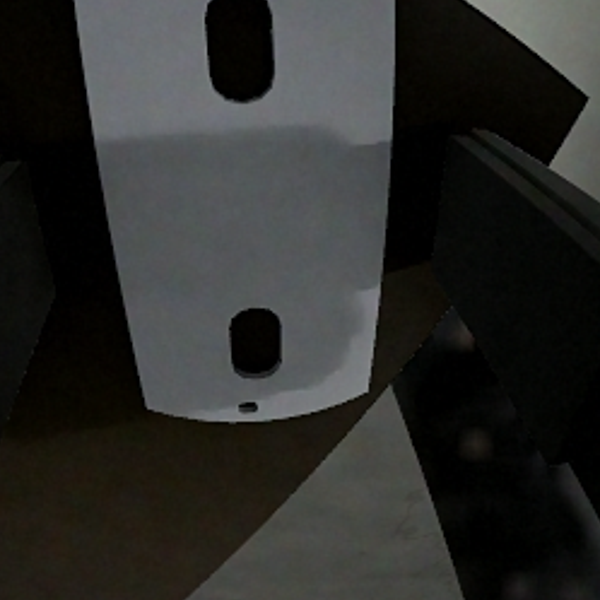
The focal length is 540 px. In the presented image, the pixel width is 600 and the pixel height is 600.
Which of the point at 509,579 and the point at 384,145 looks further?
the point at 509,579

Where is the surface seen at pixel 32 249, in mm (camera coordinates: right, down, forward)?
(-36, -7, 67)

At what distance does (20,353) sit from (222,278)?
0.035 m

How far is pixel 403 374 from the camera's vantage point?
497mm

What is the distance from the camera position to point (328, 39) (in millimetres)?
67

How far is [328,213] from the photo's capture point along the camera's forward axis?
0.267 ft

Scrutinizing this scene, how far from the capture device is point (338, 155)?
76mm

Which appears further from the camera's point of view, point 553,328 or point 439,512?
point 439,512

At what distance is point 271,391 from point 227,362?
0.036 ft

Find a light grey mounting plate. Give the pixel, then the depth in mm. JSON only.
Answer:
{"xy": [309, 167], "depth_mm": 77}

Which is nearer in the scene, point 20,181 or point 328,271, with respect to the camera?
point 20,181

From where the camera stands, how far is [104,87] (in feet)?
0.215

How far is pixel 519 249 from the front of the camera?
0.057 metres

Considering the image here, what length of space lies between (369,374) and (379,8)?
0.064m

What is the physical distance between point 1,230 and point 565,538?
33.8 cm

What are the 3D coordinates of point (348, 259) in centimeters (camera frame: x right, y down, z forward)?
(0.8, -0.6, 8.7)

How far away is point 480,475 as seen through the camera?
36.7 centimetres

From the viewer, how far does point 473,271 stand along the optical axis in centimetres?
6.9
